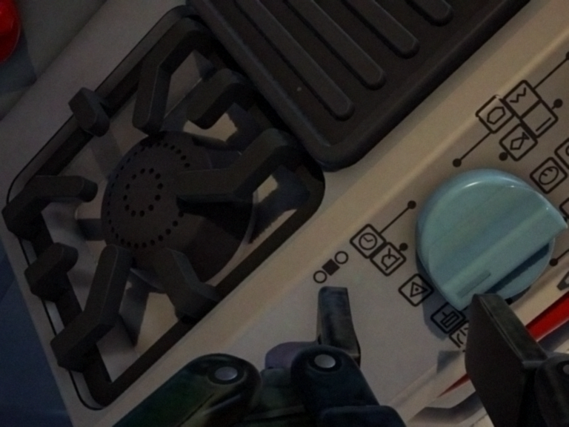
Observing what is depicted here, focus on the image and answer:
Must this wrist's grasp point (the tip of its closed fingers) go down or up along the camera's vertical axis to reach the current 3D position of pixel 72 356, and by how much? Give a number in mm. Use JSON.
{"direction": "down", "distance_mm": 23}

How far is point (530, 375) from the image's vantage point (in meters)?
0.130

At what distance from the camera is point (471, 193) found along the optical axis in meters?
0.188

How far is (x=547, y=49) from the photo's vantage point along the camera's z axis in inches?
7.32

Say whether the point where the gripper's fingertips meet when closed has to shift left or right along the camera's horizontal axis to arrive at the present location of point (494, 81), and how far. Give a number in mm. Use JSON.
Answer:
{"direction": "right", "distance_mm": 31}

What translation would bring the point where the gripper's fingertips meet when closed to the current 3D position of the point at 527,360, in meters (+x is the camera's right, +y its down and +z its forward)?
(0.018, 0.000, -0.038)

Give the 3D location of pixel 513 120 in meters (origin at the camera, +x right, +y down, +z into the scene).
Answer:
(0.067, -0.027, 0.191)

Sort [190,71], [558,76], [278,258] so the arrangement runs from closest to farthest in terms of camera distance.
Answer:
[558,76]
[278,258]
[190,71]

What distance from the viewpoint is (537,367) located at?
12.9 cm

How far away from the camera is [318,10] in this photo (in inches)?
8.91

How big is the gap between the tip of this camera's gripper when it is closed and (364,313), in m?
0.041

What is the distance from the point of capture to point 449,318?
209 mm

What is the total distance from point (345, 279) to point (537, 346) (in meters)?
0.078

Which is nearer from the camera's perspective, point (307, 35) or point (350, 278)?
point (350, 278)

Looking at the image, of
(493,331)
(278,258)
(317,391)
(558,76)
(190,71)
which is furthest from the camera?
(190,71)

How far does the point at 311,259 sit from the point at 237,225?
0.184 ft

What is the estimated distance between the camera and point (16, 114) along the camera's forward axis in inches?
12.46

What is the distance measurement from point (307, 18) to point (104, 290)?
0.121 m

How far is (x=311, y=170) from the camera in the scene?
0.223 m

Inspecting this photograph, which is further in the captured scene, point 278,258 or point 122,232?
point 122,232

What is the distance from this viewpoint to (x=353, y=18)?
0.726 ft

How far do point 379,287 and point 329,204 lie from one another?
0.101 feet

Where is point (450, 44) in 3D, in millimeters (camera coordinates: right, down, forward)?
(49, -50, 194)

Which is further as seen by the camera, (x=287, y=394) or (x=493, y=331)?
(x=493, y=331)

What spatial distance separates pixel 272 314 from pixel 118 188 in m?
0.094

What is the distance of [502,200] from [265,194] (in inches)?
4.08

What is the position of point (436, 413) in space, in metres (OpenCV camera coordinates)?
(0.095, 0.125, 0.409)
